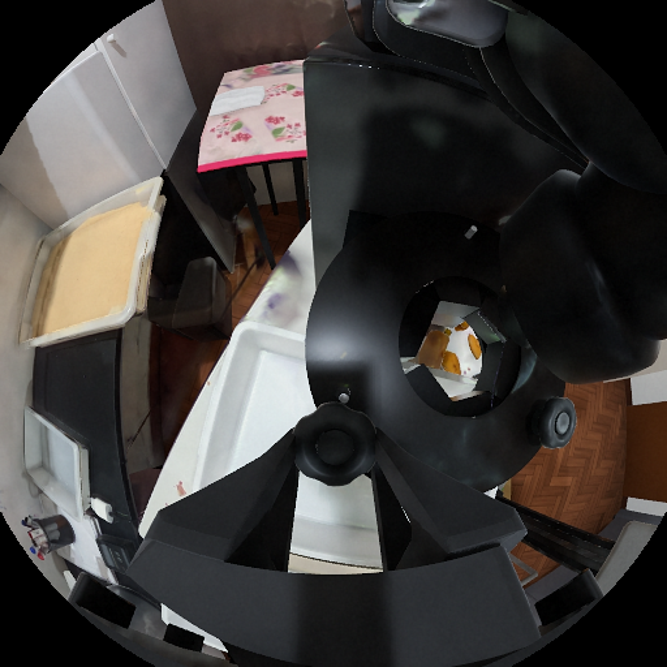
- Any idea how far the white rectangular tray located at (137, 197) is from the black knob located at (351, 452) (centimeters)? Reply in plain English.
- About 69.0 cm.
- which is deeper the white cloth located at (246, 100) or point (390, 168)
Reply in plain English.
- The white cloth located at (246, 100) is more distant.
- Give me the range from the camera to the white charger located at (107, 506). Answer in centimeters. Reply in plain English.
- Somewhere near 30.5 cm.
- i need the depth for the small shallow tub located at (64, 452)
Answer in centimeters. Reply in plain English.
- Approximately 33.5 cm.
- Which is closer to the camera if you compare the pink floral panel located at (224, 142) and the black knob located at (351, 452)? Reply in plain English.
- The black knob.
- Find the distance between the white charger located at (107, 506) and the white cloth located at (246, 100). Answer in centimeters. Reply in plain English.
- Somewhere around 103.6 cm.
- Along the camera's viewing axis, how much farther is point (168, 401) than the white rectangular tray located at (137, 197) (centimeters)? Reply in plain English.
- It's 63.6 cm deeper.
